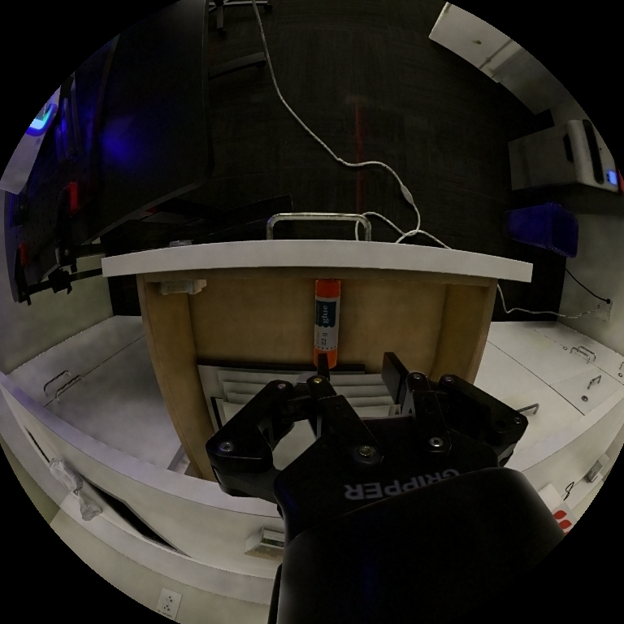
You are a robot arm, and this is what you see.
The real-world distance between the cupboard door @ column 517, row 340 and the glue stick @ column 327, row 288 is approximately 36.5 in.
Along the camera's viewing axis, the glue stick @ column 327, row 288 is 9.6 in out.
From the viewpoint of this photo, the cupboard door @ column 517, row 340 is 26.5 in away.
